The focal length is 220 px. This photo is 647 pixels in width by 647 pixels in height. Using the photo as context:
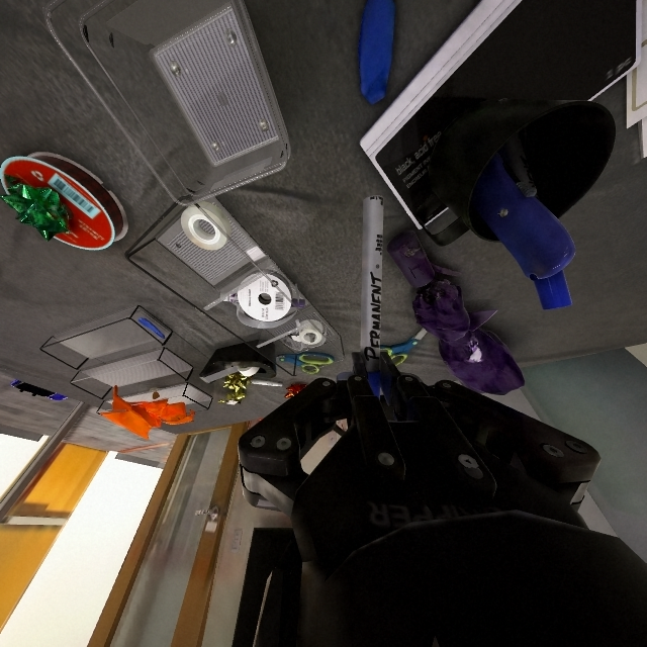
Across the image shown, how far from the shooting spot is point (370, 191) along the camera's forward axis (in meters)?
0.263

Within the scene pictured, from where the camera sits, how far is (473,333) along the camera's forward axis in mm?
399

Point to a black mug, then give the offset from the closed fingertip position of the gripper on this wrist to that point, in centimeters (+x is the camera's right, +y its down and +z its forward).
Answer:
(562, 165), offset (14.5, -15.0, -0.5)

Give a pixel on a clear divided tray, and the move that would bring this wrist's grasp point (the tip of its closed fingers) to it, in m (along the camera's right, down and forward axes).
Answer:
(136, 371), offset (-0.438, 0.073, 0.308)

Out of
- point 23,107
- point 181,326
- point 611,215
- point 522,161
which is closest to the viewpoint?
point 522,161

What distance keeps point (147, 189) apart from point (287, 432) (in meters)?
0.327

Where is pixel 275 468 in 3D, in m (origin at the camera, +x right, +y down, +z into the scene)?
(-0.017, 0.050, 0.077)

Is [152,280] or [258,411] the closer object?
[152,280]

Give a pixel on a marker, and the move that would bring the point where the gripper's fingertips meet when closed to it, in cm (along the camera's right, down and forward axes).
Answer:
[376,213], offset (-0.1, -10.1, -3.0)

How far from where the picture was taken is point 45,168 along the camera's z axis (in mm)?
225

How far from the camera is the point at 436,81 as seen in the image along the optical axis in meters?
0.187

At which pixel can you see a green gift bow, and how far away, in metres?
[28, 202], 0.233 metres

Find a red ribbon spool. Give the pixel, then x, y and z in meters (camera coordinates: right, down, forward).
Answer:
(108, 216), at (-0.252, -0.125, 0.260)

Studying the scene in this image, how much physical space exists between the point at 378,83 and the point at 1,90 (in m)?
0.345

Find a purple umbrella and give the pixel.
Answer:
(482,360)

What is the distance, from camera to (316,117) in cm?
21.6

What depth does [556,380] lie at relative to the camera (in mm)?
1439

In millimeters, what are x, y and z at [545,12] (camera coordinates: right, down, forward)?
(162, -227, 162)

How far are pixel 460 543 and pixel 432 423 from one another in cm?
5.5

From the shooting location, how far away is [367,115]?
8.45 inches

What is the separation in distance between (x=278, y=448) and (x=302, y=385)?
53.2cm

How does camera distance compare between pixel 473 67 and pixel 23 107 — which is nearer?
pixel 473 67

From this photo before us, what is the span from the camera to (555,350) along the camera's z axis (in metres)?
0.483
